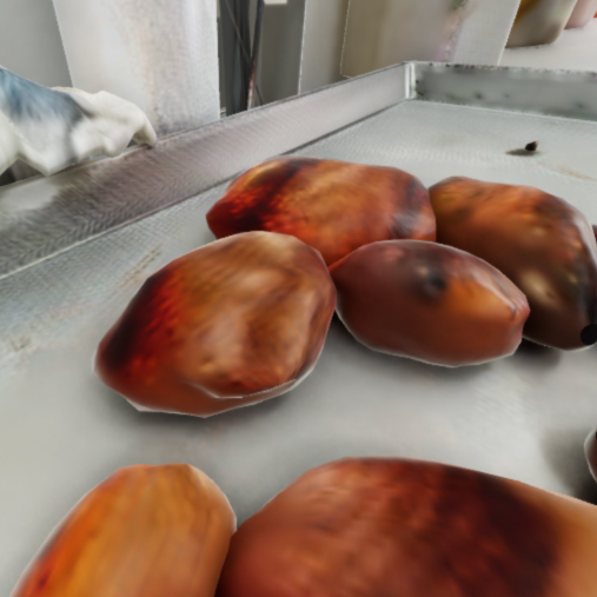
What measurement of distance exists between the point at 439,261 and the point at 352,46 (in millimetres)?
342

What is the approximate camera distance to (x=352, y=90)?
0.241 metres

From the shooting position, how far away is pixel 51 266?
11.0 cm

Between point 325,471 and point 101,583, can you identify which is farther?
point 325,471

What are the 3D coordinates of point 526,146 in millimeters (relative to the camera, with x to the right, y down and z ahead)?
(100, -77, 214)

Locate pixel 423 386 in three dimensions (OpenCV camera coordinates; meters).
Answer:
(0.023, 0.017, 0.098)

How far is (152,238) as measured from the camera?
12.9 cm

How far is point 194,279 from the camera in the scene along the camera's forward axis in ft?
0.241

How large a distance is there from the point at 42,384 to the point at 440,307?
89 millimetres

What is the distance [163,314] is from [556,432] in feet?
0.259

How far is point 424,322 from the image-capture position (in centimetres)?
8.8

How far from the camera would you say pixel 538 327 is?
0.331 ft

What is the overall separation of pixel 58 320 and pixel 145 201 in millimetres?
67

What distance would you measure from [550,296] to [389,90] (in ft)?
0.731

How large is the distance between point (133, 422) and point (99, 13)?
0.152 meters

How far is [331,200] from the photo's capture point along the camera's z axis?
10.8 centimetres

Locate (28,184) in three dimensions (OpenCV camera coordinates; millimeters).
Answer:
(-99, -42, 109)

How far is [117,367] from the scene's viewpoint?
0.220 feet

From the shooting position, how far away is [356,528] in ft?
0.173
